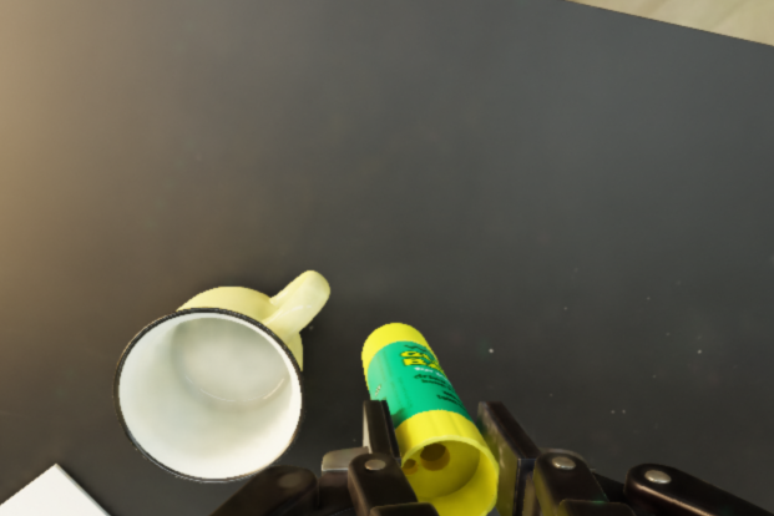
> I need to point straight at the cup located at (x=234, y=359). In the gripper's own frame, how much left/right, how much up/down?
Left by 9.1 centimeters / down by 4.0 centimeters.
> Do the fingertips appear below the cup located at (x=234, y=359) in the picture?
Yes.
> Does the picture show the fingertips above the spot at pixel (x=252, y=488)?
Yes.
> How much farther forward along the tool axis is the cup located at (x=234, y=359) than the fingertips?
Approx. 19.1 centimeters.
